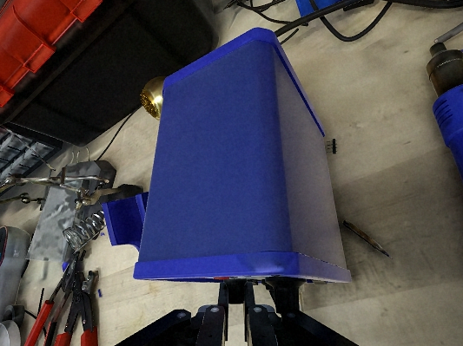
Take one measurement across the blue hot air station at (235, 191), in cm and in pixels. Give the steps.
True span: about 18.6 cm
Endpoints: (132, 245), (324, 146)
Apparent span = sqrt((324 - 132)^2 + (245 - 146)^2) = 216 px
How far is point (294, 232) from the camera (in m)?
0.11
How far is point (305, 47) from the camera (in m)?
0.32
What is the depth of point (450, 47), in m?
0.23
